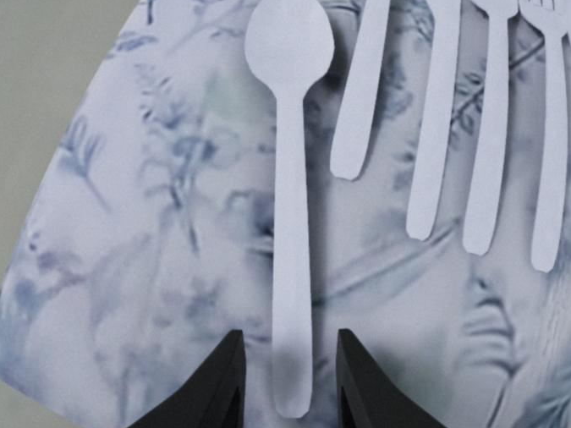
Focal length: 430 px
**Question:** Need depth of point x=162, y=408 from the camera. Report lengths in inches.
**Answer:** 2.7

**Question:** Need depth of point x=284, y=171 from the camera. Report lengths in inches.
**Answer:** 5.2

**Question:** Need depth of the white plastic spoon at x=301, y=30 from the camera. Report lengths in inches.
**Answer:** 6.1

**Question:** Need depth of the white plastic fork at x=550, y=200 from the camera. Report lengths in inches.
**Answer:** 5.1

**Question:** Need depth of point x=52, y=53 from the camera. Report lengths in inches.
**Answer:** 43.4

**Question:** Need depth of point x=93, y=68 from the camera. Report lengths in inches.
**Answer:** 42.3

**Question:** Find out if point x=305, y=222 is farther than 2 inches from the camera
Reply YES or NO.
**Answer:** YES.

